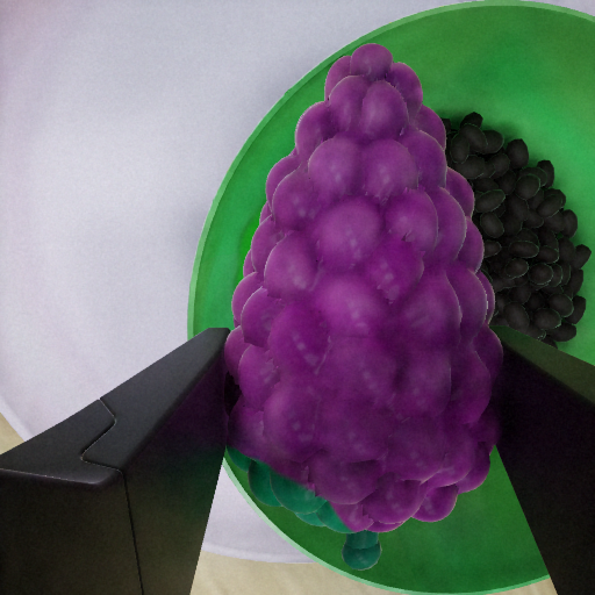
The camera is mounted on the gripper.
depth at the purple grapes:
84 mm
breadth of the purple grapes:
40 mm
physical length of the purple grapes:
85 mm
